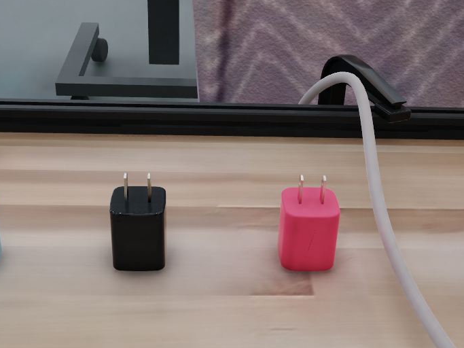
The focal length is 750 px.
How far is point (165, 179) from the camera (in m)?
0.514
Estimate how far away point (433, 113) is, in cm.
58.2
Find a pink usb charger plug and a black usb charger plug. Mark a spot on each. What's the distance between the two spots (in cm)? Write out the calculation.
Pink usb charger plug: at (298, 240), depth ≈ 41.7 cm
Black usb charger plug: at (142, 223), depth ≈ 40.5 cm
Offset in the image plane ≈ 8.6 cm
Depth offset = 41.7 - 40.5 = 1.2 cm
Straight-line distance = √(offset in the image plane² + depth offset²) = √(8.6² + 1.2²) = 8.7 cm
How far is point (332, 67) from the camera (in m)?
0.632
